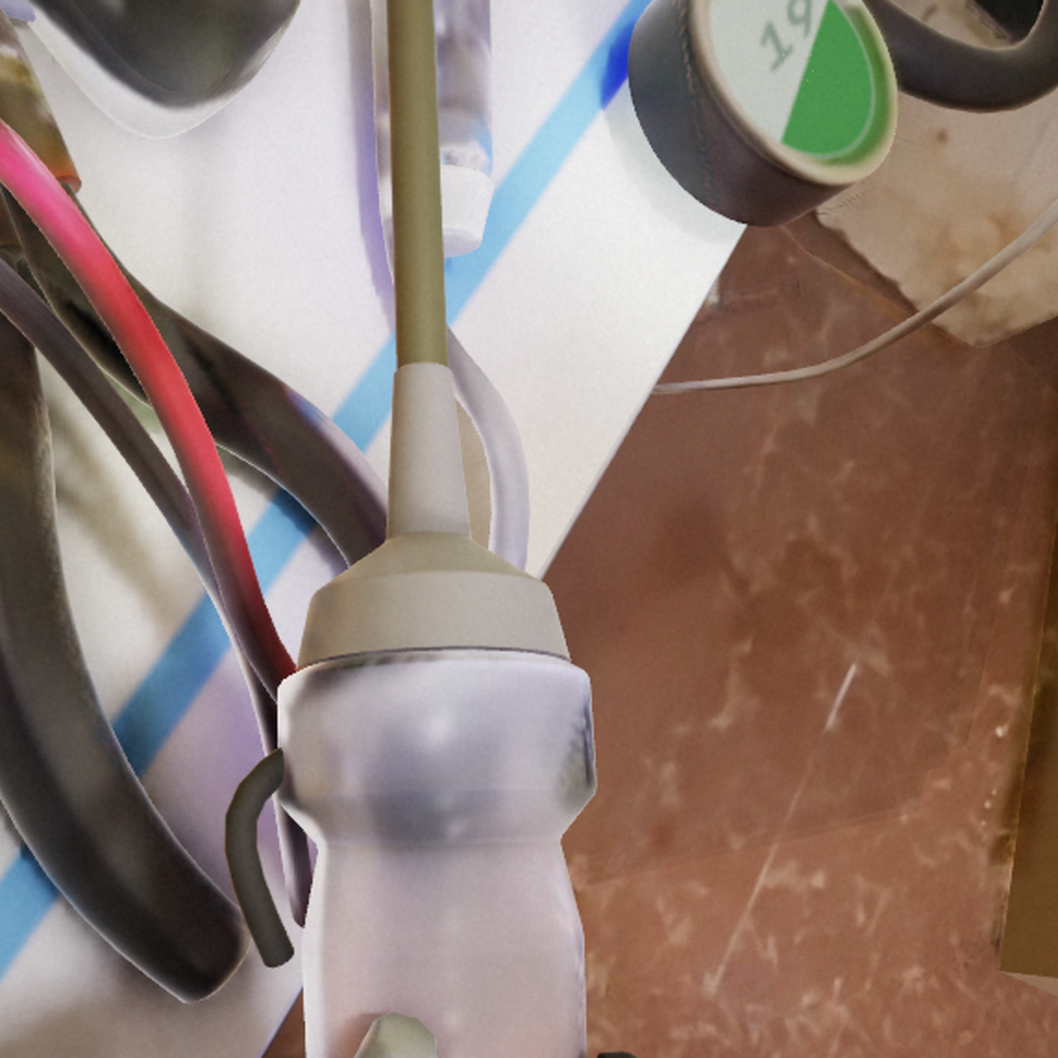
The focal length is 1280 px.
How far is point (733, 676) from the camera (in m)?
1.235
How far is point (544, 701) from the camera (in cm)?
10.5
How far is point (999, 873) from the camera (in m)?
1.341
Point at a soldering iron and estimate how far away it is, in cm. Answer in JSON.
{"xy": [446, 916], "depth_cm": 10.0}
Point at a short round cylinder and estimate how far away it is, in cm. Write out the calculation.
Pixel: (770, 115)
Opposite edges: (636, 113), (897, 113)
Size in pixels = 897 − 636 = 261 px
Physical size ≈ 5.0 cm
Distance from the camera = focal length × physical size ÷ size in pixels = 1280 × 5.0 ÷ 261 = 24.5 cm
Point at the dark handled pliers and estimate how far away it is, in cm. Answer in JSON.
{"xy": [45, 724], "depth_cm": 15.9}
